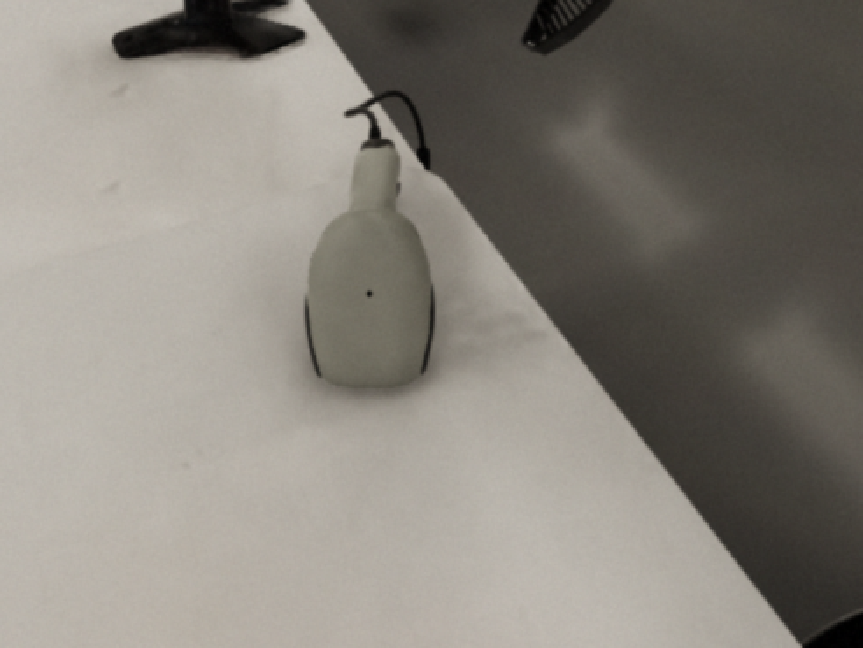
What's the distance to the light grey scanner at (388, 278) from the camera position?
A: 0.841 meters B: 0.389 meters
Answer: B
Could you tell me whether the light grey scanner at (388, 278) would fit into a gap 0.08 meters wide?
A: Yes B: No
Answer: A
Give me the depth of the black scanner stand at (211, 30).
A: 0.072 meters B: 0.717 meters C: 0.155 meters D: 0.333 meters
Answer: B
